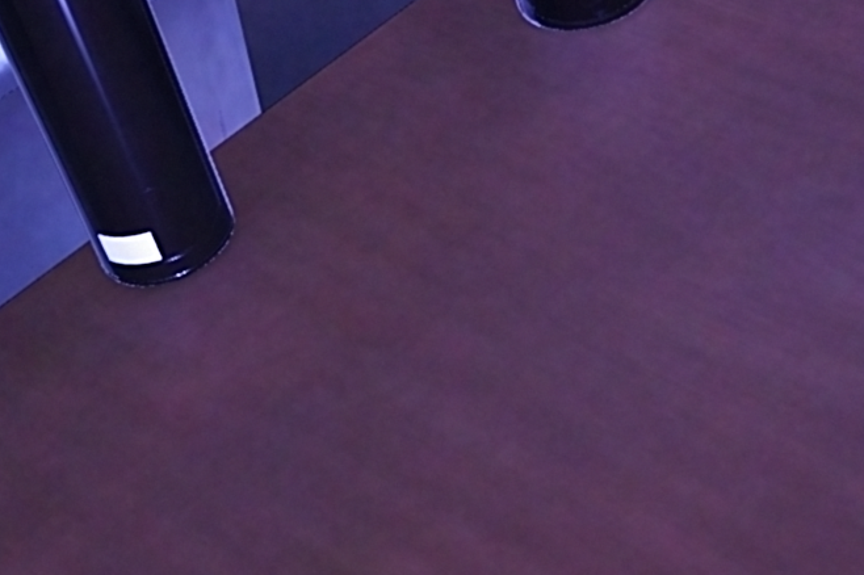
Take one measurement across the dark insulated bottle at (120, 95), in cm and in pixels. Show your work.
True span: about 6.4 cm
Endpoints: (40, 133), (175, 70)
Apparent span = sqrt((175 - 40)^2 + (133 - 70)^2) = 149 px
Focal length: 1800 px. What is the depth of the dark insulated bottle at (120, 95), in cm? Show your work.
Distance from the camera = focal length * true span / apparent span = 1800 * 6.4 / 149 = 77.3 cm
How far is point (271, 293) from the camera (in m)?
0.81
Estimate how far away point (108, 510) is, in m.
0.72
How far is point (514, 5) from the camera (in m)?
0.94
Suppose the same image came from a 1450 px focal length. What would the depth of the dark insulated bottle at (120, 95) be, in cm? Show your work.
Distance from the camera = focal length * true span / apparent span = 1450 * 6.4 / 149 = 62.3 cm
